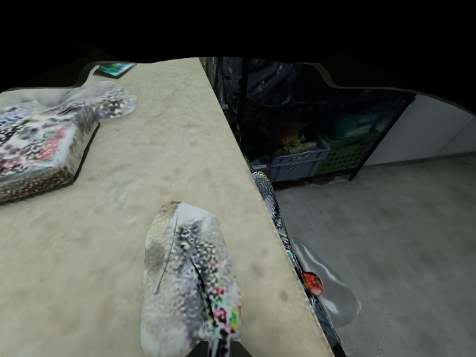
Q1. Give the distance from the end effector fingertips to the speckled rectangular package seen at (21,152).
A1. 208mm

